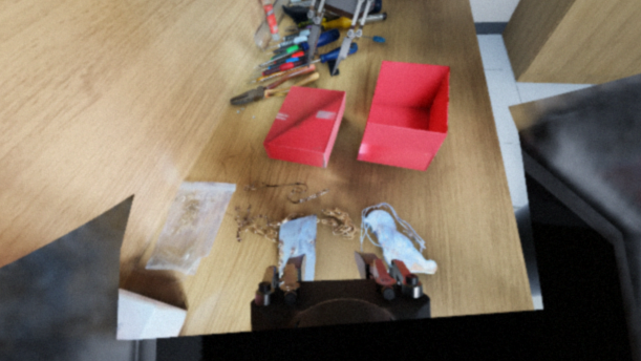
Query: depth from camera for the open red box at (399,96)
Use centimetres. Roughly is fine.
Result: 38
Query: Distance from camera: which is greater, the red capped tube at (270,16) or the spot at (440,110)?
Result: red capped tube at (270,16)
Query: How long would a straight line from the open red box at (399,96) to the spot at (289,271) be? Use centimetres. Roughly is fine.
Result: 34
Query: For my depth test, please say which of the spot at (422,132) and the spot at (621,44) is the farther object.
Result: spot at (621,44)
Query: Tell me: the spot at (289,271) or the spot at (287,147), which is nearer the camera?
Result: spot at (289,271)
